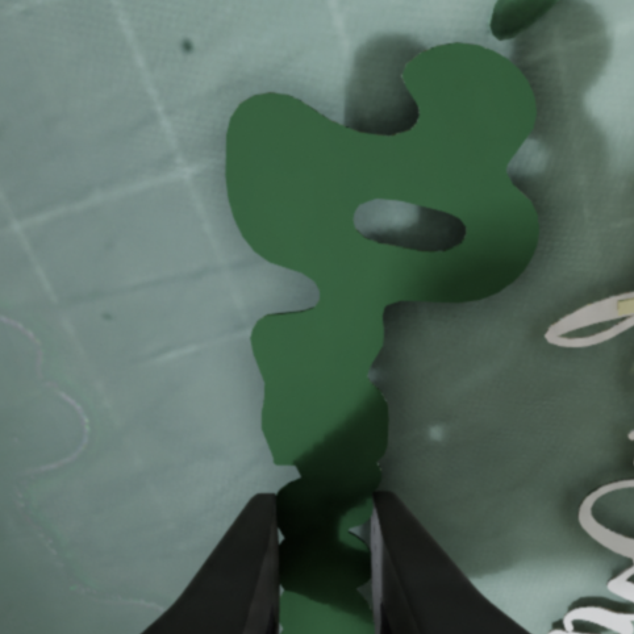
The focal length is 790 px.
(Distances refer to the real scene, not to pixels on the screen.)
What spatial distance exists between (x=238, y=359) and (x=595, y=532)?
2.61 inches

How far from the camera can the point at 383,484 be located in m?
0.131

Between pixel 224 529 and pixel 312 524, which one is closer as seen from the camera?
pixel 312 524

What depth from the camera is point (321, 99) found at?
0.104 m

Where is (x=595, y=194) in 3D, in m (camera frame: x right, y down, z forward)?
(0.038, -0.017, 0.110)

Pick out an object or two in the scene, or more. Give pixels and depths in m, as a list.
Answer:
- green lettering cutout (472, 107): 0.084 m

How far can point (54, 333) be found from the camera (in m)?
0.119

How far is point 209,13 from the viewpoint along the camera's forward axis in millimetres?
99

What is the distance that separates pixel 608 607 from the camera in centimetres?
14.4

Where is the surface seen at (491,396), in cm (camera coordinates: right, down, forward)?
(2.7, 1.2, 12.4)

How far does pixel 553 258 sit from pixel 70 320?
0.071 meters

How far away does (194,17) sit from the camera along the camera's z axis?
3.91 inches

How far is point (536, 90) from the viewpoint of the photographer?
103 mm

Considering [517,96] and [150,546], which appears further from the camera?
[150,546]

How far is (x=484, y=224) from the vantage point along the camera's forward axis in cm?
8.9

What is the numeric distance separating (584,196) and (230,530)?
0.213 ft

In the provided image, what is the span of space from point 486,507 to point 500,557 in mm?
12

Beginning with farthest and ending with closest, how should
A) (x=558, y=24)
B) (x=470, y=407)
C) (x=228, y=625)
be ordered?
(x=470, y=407) > (x=558, y=24) > (x=228, y=625)
